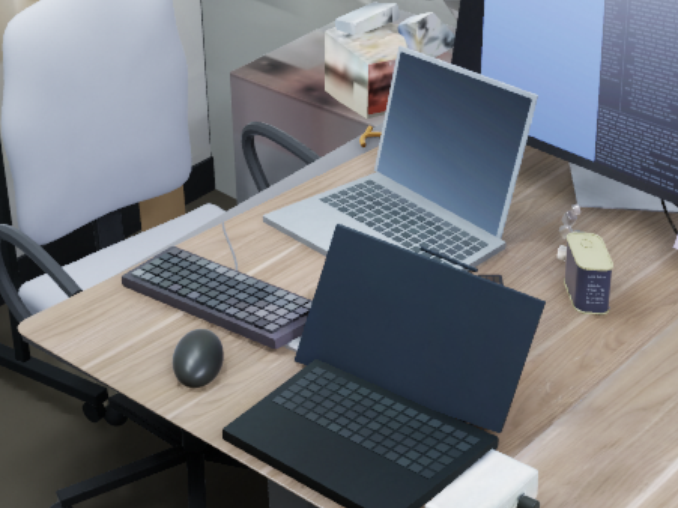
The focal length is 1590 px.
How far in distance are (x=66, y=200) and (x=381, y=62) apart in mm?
660

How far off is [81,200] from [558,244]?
100.2cm

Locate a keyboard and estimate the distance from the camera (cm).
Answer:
(164, 272), 246.1 cm

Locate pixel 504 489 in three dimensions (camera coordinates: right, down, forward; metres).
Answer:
(0.200, 0.285, 1.925)

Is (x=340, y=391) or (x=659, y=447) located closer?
(x=659, y=447)

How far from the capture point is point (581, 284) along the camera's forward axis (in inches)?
93.44

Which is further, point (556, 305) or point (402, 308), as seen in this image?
point (556, 305)

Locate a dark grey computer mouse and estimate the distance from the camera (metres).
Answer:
(196, 359), 2.251 metres

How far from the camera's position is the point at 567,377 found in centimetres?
225.7

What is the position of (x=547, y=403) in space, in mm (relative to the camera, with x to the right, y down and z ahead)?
(290, 208, 2207)

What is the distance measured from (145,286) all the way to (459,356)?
21.64 inches

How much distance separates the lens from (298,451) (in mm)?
2097

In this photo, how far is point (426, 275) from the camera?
7.172 ft

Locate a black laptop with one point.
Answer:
(366, 438)

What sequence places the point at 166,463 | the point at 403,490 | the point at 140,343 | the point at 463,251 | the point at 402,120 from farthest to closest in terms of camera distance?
the point at 166,463 → the point at 402,120 → the point at 463,251 → the point at 140,343 → the point at 403,490

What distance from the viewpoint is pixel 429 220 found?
2608 mm

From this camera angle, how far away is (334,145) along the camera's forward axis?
3.202 m

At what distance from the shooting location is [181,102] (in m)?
3.172

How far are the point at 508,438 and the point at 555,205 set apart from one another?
637 millimetres

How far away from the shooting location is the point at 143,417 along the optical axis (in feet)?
11.150
